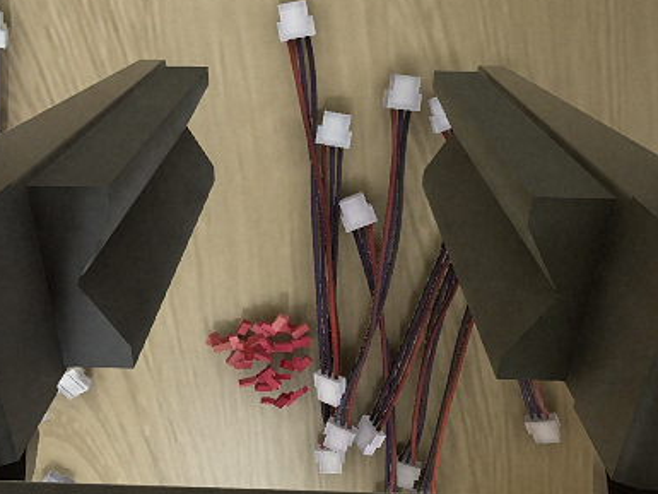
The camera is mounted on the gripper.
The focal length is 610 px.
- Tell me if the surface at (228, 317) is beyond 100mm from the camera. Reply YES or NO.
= YES
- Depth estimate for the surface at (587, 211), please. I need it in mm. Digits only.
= 56
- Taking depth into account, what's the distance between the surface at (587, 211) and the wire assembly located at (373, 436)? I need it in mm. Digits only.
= 160
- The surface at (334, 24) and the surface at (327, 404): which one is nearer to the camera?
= surface at (334, 24)
